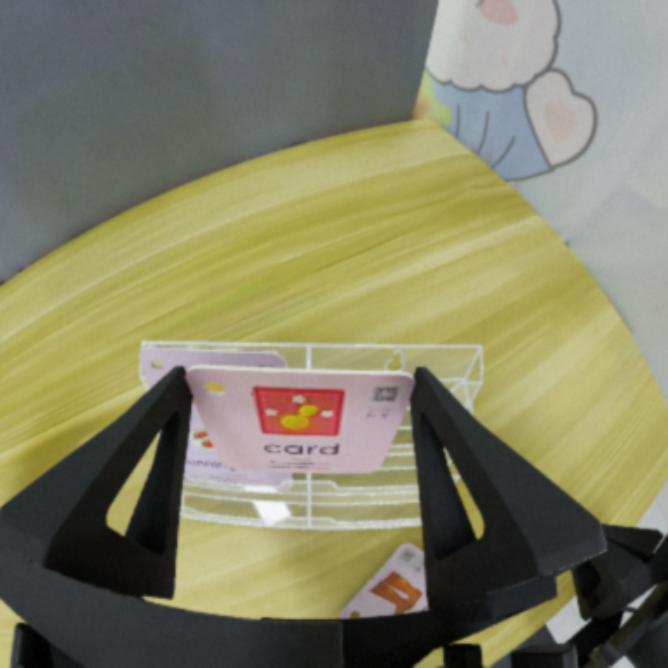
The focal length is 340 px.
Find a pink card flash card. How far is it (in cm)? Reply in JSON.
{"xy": [261, 423], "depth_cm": 12.8}
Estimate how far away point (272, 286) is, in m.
0.305
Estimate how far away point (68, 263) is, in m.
0.328
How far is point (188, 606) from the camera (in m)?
0.189
